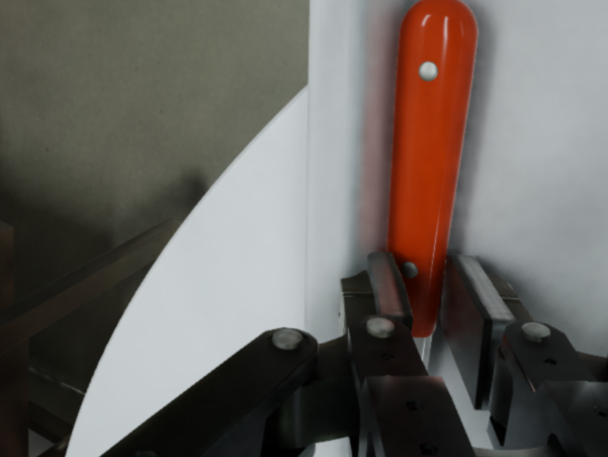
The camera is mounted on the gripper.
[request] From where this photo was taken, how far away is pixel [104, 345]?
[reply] 1341 mm.
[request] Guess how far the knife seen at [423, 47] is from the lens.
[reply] That's 147 mm.
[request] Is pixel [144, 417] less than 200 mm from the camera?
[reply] No.
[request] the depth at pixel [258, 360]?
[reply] It's about 115 mm away.
